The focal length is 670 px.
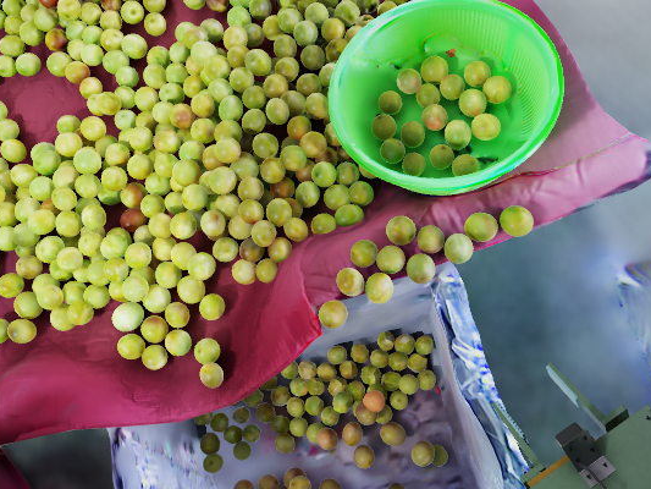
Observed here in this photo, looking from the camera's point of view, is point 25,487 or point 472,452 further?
point 25,487

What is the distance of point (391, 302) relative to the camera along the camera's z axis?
91.0 cm

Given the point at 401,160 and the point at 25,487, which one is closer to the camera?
the point at 401,160

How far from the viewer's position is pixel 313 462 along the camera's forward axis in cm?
109.5

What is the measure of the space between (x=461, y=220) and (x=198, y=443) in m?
0.61

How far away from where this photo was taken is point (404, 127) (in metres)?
0.85

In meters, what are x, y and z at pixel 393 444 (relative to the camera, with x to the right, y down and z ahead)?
(0.107, 0.313, 1.050)

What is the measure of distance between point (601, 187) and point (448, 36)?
279mm

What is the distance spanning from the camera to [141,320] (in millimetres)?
870

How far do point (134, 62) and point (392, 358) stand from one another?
0.61 metres

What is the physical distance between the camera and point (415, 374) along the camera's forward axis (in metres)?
1.11

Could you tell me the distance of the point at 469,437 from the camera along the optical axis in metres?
0.96

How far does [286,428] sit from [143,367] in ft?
1.05

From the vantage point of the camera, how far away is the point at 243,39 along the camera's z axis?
0.94 m

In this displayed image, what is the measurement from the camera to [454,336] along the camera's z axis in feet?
2.79

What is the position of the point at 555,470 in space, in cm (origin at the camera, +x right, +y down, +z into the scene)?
(21.2, 20.8, 61.7)

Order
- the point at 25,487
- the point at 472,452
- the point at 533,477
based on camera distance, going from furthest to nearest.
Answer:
the point at 25,487 → the point at 472,452 → the point at 533,477
